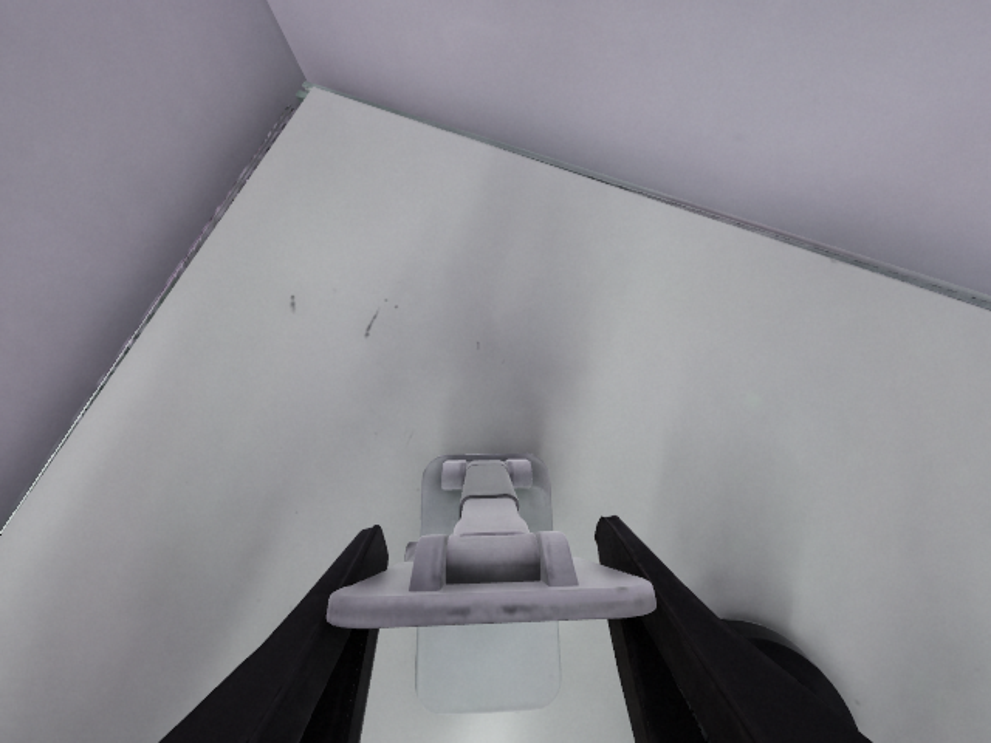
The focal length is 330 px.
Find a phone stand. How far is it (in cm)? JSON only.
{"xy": [488, 599], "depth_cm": 5.7}
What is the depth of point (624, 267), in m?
0.260
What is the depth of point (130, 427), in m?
0.227
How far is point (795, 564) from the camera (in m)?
0.211
